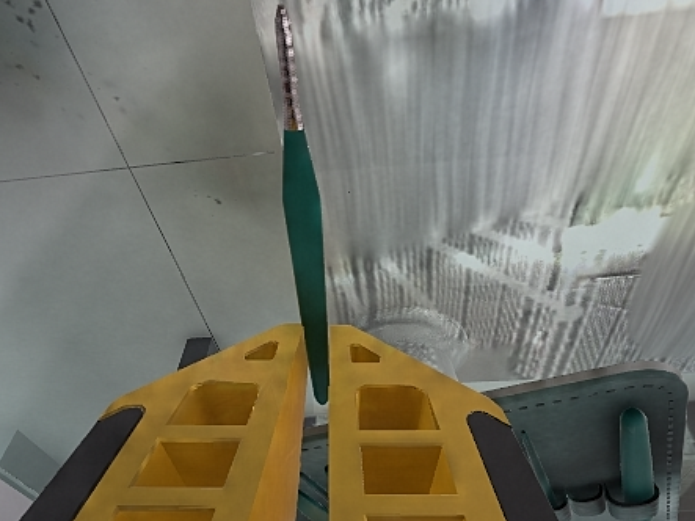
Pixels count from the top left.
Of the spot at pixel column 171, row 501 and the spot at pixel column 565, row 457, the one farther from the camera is the spot at pixel column 565, row 457.
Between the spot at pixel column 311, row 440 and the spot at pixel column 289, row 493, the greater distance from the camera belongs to the spot at pixel column 311, row 440.
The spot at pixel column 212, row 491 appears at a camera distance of 0.055 m.
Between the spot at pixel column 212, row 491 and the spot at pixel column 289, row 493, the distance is 0.030 m.
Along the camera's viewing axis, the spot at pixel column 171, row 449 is 0.065 m out.
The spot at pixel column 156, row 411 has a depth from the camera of 0.068 m.
